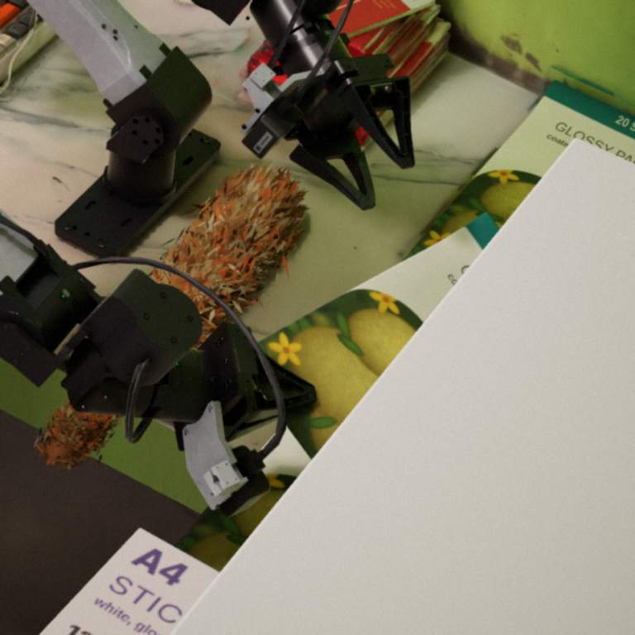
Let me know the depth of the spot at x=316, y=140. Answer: I'd estimate 7.1 feet.
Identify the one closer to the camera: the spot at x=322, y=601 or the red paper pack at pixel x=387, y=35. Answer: Looks like the spot at x=322, y=601.
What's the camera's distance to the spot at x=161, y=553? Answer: Its depth is about 6.1 feet.
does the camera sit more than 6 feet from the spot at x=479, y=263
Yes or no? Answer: No.
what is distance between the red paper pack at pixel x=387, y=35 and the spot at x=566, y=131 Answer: approx 0.7 feet
